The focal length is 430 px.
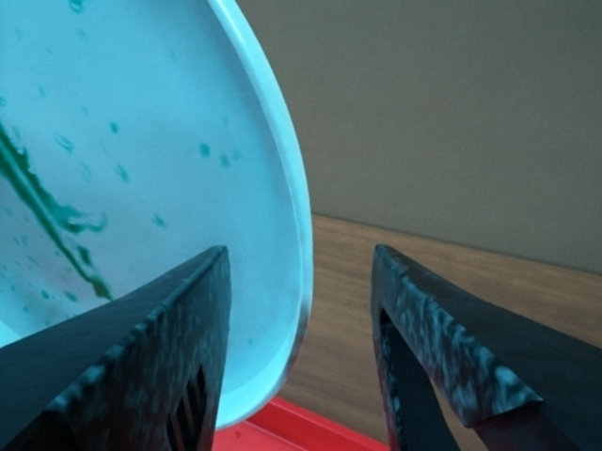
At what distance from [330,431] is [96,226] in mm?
196

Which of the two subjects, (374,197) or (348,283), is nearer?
(348,283)

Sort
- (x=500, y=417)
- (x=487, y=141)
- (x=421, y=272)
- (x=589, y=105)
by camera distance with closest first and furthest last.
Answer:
(x=500, y=417)
(x=421, y=272)
(x=589, y=105)
(x=487, y=141)

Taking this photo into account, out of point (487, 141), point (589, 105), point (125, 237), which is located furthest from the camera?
point (487, 141)

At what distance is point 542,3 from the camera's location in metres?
0.339

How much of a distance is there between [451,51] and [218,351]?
1.231ft

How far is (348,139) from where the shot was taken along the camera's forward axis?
0.458m

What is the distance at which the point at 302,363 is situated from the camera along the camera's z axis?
33.5 cm

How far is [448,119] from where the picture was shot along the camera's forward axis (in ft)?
1.340

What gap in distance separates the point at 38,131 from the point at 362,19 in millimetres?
339

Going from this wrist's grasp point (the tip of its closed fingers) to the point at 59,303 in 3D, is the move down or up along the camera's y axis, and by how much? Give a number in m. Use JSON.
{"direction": "down", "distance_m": 0.022}

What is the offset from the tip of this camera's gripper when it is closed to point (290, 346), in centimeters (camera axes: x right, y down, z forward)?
(-0.3, 2.0, 1.1)

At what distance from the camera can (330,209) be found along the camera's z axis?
0.509 m

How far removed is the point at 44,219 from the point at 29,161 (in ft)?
0.073

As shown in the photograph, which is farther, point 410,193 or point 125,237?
point 410,193

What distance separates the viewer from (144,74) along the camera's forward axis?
0.105m

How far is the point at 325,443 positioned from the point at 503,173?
29.4 centimetres

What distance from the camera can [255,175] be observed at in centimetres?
10.7

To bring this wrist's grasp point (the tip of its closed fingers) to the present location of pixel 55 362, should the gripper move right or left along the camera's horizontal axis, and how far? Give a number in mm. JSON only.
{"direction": "left", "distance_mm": 23}

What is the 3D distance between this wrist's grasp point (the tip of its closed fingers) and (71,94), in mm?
81

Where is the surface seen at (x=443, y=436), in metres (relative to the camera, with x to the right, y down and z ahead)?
(0.024, 0.036, 0.074)

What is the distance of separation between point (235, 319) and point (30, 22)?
0.099 meters

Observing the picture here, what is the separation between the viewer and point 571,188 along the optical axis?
0.394 meters

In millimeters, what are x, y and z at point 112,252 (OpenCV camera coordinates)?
(-63, 9, 145)

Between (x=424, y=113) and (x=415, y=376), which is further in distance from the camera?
(x=424, y=113)

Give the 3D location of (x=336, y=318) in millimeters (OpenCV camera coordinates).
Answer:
(30, 81, 374)

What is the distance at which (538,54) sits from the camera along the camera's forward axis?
0.356 m
